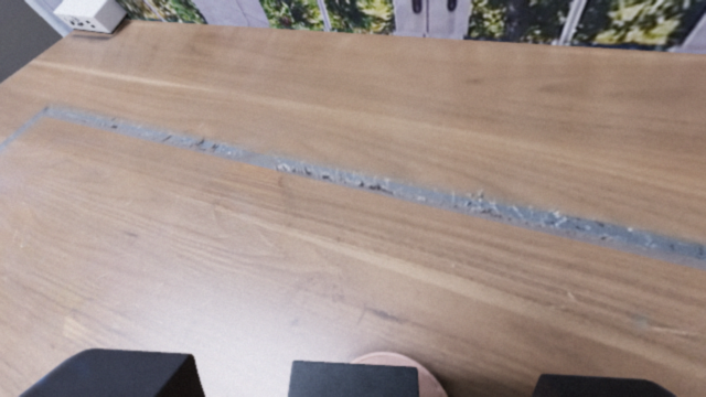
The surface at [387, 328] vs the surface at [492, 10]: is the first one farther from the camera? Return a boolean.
False

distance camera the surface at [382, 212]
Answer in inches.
Around 11 inches.

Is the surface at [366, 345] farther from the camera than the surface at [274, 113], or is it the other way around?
The surface at [274, 113].

